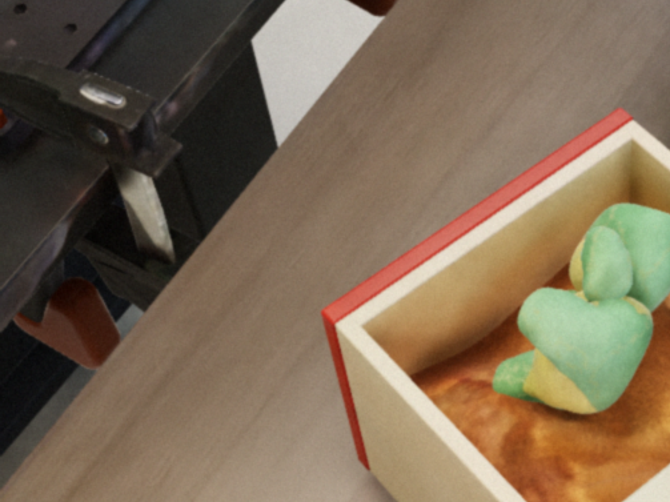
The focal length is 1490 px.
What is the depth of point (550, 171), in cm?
44.3
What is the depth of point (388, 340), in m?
0.430
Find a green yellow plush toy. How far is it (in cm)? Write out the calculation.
Pixel: (576, 348)
Endpoints: (538, 402), (660, 211)
Size in the image = √((660 − 538)² + (402 − 211)²) = 227 px
True size ≈ 6.3 cm
Depth = focal length × true size / size in the image = 1490 × 6.3 / 227 = 41.4 cm
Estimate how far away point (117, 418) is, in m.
0.513
